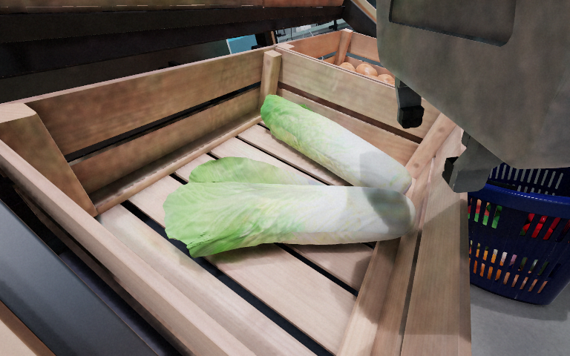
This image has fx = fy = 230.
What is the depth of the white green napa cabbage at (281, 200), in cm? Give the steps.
Physical size ≈ 27.0 cm
Edge pixels: (164, 211), (395, 190)
Size in pixels = √((395 - 164)² + (211 - 190)²) = 232 px
Depth = focal length × physical size / size in pixels = 230 × 27.0 / 232 = 26.8 cm
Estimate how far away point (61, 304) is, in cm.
12.7
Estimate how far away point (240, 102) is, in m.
0.470
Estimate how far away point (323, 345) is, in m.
0.227
